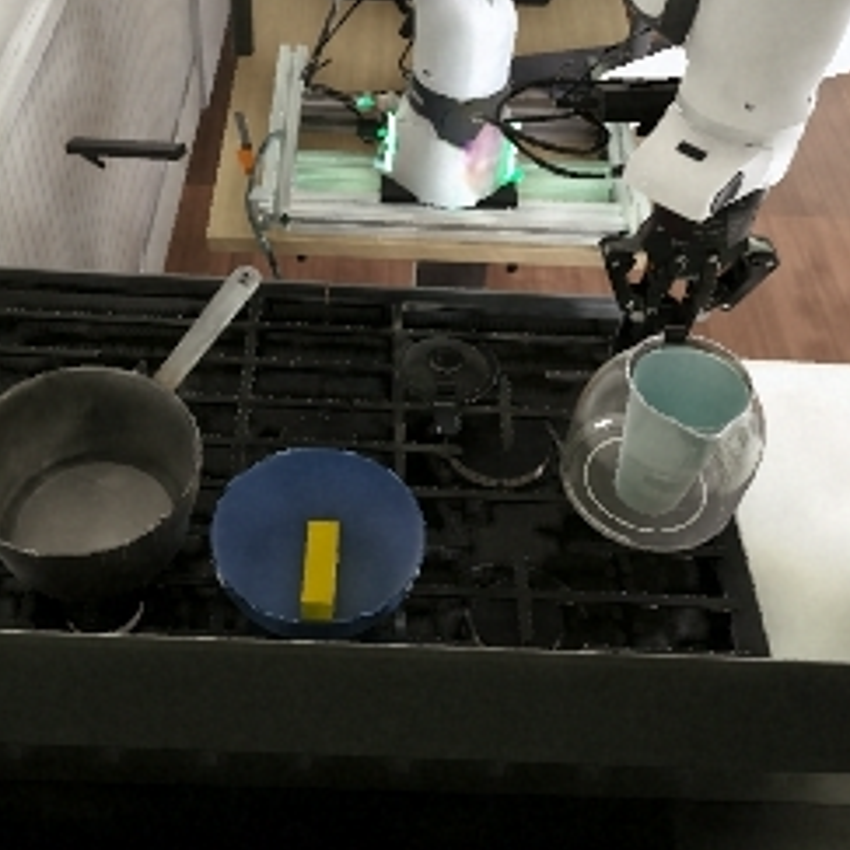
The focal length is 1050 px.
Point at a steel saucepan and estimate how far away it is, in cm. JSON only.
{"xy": [110, 456], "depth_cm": 94.8}
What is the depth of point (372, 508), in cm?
89.3
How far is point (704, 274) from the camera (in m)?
0.80
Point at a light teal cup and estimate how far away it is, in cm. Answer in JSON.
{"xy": [715, 393], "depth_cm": 84.5}
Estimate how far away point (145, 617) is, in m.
0.91
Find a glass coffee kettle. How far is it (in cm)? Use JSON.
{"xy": [641, 494], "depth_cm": 81.4}
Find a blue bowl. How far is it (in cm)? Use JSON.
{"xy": [257, 582], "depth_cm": 86.7}
